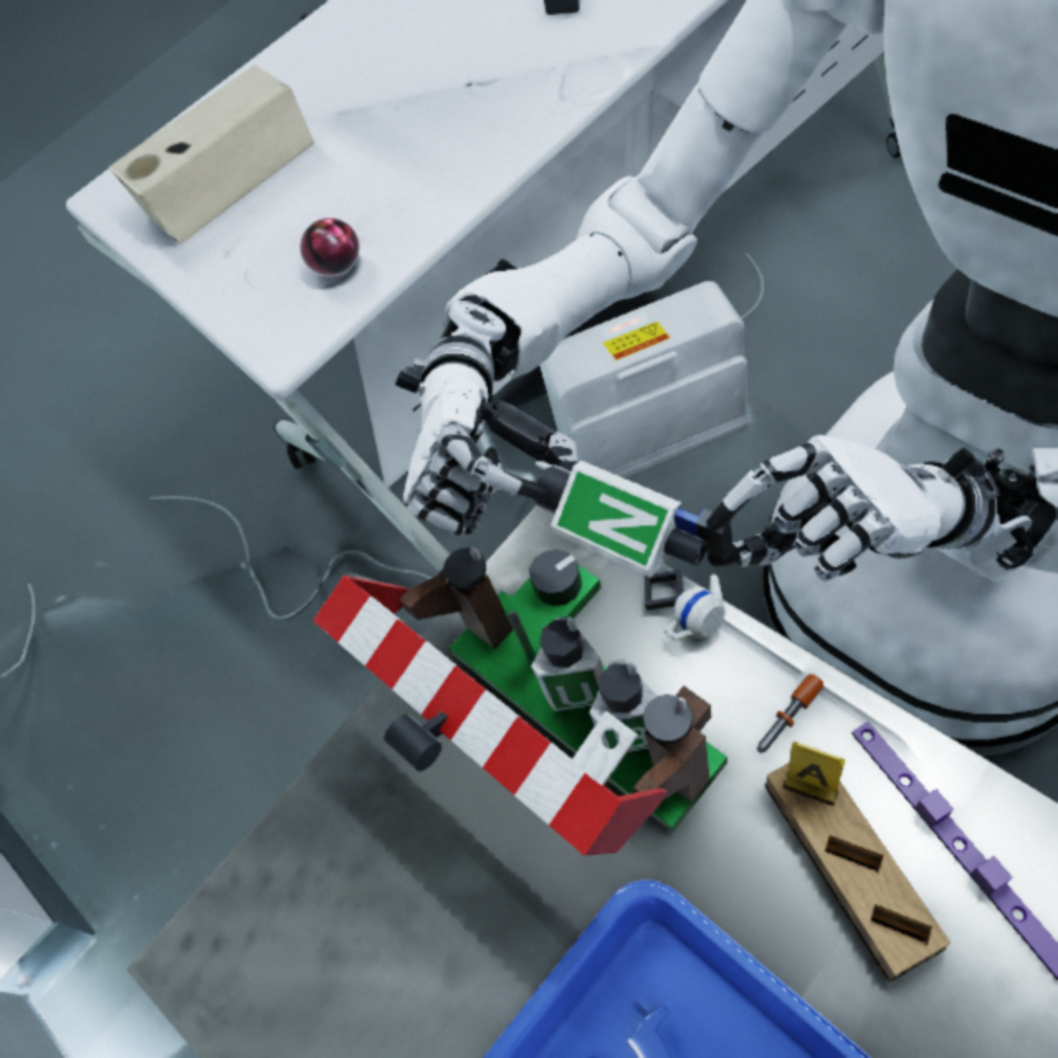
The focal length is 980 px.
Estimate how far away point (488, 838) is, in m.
0.779
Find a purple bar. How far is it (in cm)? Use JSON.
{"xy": [977, 865], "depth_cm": 69.8}
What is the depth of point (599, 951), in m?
0.703
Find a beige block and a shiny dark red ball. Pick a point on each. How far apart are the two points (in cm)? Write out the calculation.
Beige block: pixel (200, 149), depth ~ 125.9 cm
Shiny dark red ball: pixel (316, 248), depth ~ 116.6 cm
Offset in the image plane ~ 22.8 cm
Depth offset = 125.9 - 116.6 = 9.3 cm
Total distance = sqrt(offset in the image plane**2 + depth offset**2) = sqrt(22.8**2 + 9.3**2) = 24.6 cm
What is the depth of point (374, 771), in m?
0.826
